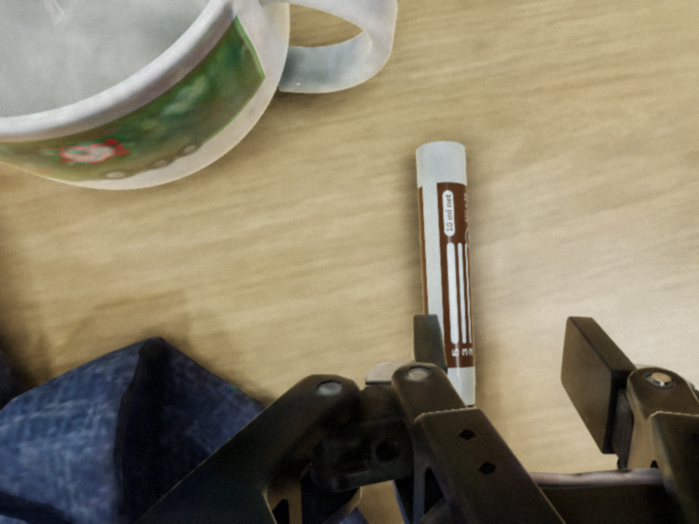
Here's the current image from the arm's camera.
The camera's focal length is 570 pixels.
<question>What's the depth to the brown white marker at (450, 161)? Answer in a sentence.</question>
<answer>The z-distance from the camera to the brown white marker at (450, 161) is 0.198 metres.</answer>
<question>Need depth of the spot at pixel (342, 309) from the camera. Answer in a sentence.</question>
<answer>The camera sees the spot at pixel (342, 309) at a depth of 0.211 metres.</answer>
<question>Which is closer to the camera if you compare the spot at pixel (451, 60) and the spot at pixel (393, 415)? Answer in a sentence.</question>
<answer>Checking the spot at pixel (451, 60) against the spot at pixel (393, 415), the one with less depth is the spot at pixel (393, 415).</answer>
<question>What distance separates the spot at pixel (248, 239) from the camera? Answer in a sentence.</question>
<answer>Seen from the camera, the spot at pixel (248, 239) lies at a depth of 0.218 metres.</answer>
<question>How far apart, point to point, are the brown white marker at (450, 161) and the spot at pixel (358, 136)? Answer in a sentence.</question>
<answer>The straight-line distance between the brown white marker at (450, 161) and the spot at pixel (358, 136) is 0.042 metres.</answer>
